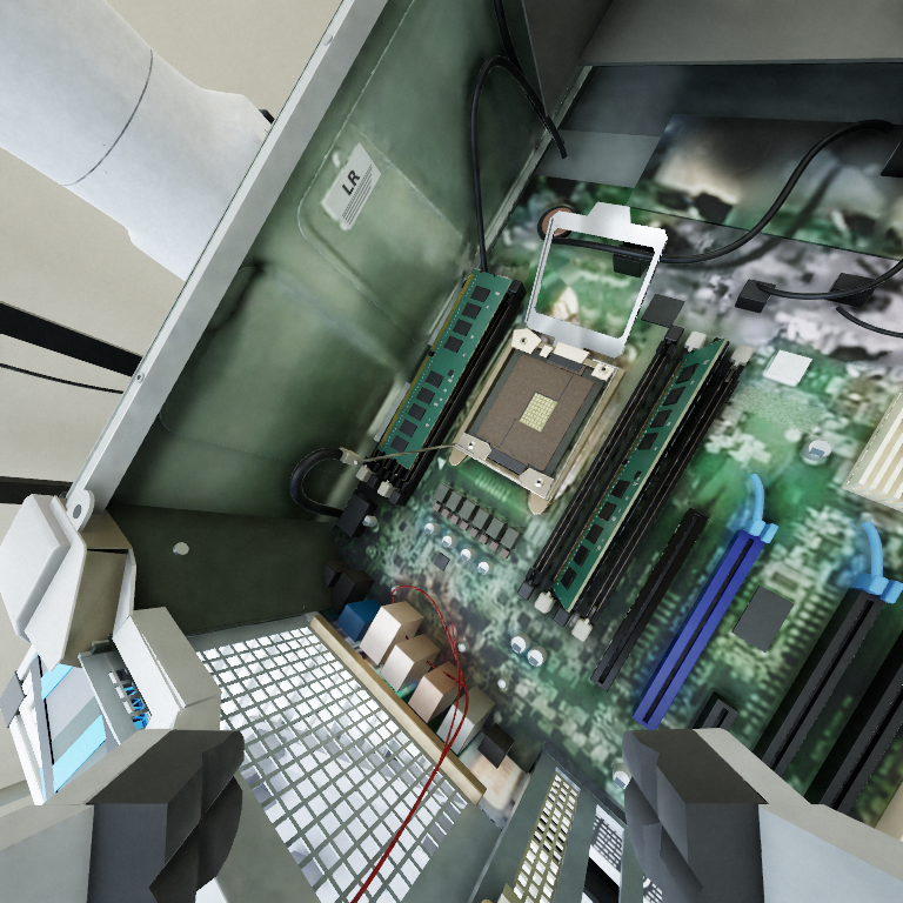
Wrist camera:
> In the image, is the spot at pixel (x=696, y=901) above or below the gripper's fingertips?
Below
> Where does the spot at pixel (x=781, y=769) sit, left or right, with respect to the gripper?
right
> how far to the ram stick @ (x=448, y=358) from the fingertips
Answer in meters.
0.220
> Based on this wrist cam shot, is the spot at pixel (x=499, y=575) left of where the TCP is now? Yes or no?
No
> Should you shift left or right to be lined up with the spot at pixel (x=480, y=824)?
right
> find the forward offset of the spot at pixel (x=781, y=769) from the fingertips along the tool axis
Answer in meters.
0.093
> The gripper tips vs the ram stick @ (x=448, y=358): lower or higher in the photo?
Lower
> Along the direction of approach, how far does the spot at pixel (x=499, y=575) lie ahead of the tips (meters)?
0.160
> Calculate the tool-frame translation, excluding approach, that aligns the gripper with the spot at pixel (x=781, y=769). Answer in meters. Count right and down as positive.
[0.128, 0.062]
